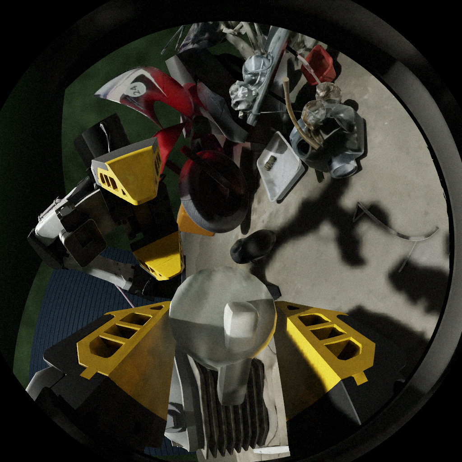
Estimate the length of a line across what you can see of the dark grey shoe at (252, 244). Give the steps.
Actual size ≈ 11.8 cm
Edges: (248, 235), (259, 258)
Size in the image = √((259 - 248)² + (258 - 235)²) = 25 px
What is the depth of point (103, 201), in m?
0.16
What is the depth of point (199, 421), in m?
0.10
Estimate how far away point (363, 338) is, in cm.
4.0
